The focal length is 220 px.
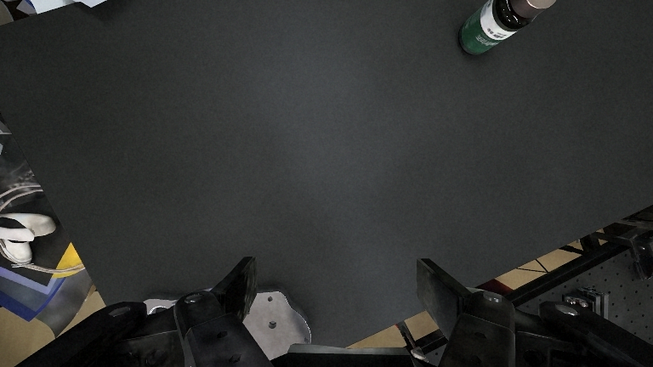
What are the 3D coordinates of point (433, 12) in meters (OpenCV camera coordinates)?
(0.187, -0.301, 0.388)

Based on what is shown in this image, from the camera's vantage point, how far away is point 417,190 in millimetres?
409

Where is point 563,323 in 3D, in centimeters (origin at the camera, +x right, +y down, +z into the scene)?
(6.8, 4.0, 6.3)

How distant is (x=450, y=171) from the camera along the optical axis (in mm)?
414

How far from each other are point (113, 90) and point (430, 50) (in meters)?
0.525

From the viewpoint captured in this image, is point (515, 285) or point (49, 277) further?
point (515, 285)

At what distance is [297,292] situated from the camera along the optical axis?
0.398 metres

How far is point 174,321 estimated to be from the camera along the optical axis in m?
0.071

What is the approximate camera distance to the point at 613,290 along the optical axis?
1.530ft

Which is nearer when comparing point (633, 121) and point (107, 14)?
point (107, 14)

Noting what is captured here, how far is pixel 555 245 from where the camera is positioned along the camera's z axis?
0.451m

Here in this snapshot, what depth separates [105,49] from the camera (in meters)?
0.337

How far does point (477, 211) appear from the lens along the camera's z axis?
16.77 inches

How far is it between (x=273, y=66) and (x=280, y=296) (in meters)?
0.384

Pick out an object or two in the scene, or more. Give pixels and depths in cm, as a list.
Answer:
- bottle (474, 38): 36.5 cm

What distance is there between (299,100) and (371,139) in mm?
142

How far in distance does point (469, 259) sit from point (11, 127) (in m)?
0.793

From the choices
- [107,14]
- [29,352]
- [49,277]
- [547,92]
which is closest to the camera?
[107,14]
